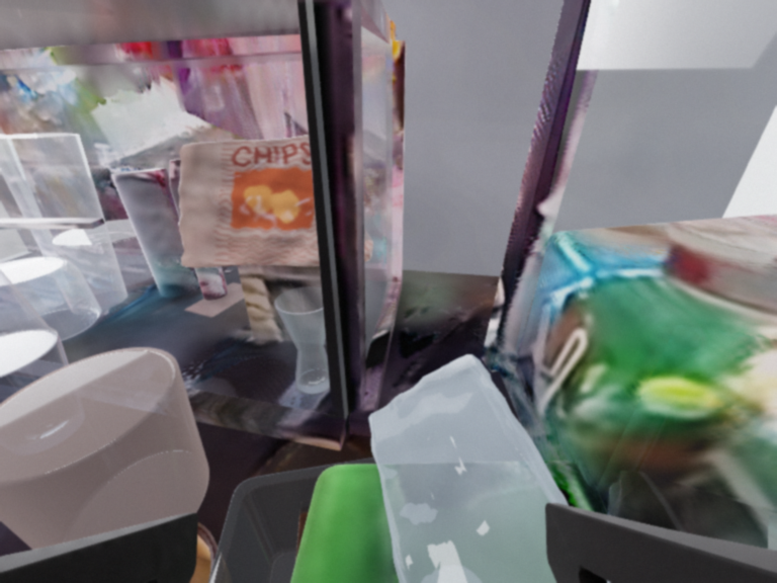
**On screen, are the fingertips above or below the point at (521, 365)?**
below

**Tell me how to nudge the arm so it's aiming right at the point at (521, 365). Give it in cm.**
10.7 cm right; 1.7 cm up

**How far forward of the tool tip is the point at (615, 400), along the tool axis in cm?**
6.2 cm

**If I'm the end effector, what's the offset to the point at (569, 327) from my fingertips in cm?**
10.7 cm right; 4.9 cm up; 10.1 cm forward

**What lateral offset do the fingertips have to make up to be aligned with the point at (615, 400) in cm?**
10.5 cm right

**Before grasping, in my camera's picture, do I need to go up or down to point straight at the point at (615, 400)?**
up

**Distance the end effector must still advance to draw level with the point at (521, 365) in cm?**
17.2 cm

